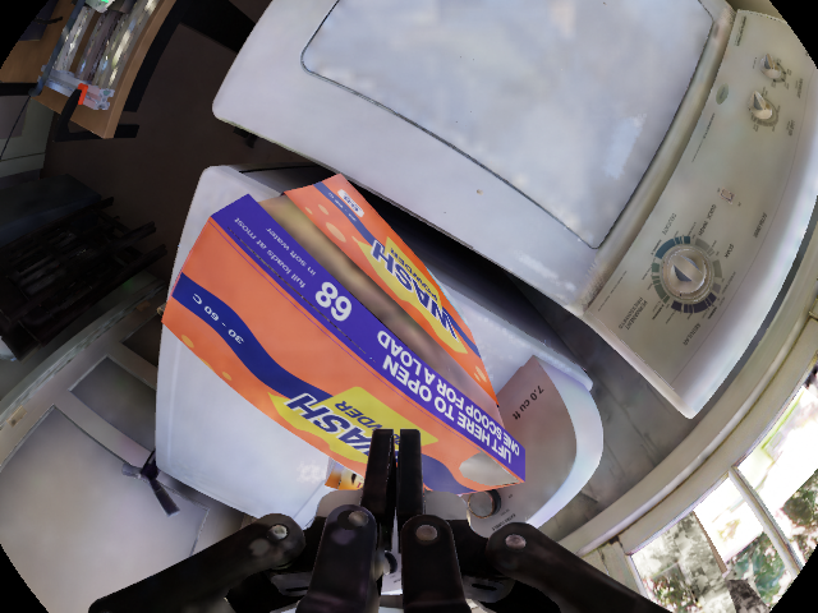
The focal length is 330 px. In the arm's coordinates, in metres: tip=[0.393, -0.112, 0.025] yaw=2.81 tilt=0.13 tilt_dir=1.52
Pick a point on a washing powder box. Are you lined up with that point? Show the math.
Washing powder box: at (336, 294)
Going straight down, the gripper lands at: (397, 379)
Offset right in the picture ≈ -0.026 m
Offset up in the picture ≈ 0.036 m
Picture right, in the arm's axes = (cos(yaw), sin(yaw)) = (cos(2.81), sin(2.81)) = (-0.946, 0.326)
Picture up, in the arm's axes = (-sin(yaw), cos(yaw)) = (-0.326, -0.946)
Move = offset right · picture right + offset up · picture up = -0.026 · (-0.946, 0.326) + 0.036 · (-0.326, -0.946) = (0.013, -0.043) m
Target = tip + move = (0.393, -0.112) + (0.013, -0.043) = (0.406, -0.155) m
Distance to move = √(0.013² + (-0.043)²) = 0.045 m
Lined up (within 0.02 m)? 0.045 ≥ 0.02, so no
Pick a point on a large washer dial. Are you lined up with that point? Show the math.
Large washer dial: at (684, 282)
Going straight down, the gripper lands at: (397, 379)
Offset right in the picture ≈ 0.327 m
Offset up in the picture ≈ -0.002 m
Picture right, in the arm's axes = (cos(yaw), sin(yaw)) = (cos(2.81), sin(2.81)) = (-0.946, 0.326)
Picture up, in the arm's axes = (-sin(yaw), cos(yaw)) = (-0.326, -0.946)
Move = offset right · picture right + offset up · picture up = 0.327 · (-0.946, 0.326) + (-0.002) · (-0.326, -0.946) = (-0.309, 0.108) m
Target = tip + move = (0.393, -0.112) + (-0.309, 0.108) = (0.084, -0.004) m
Distance to move = √((-0.309)² + 0.108²) = 0.327 m
Lined up (within 0.02 m)? 0.327 ≥ 0.02, so no
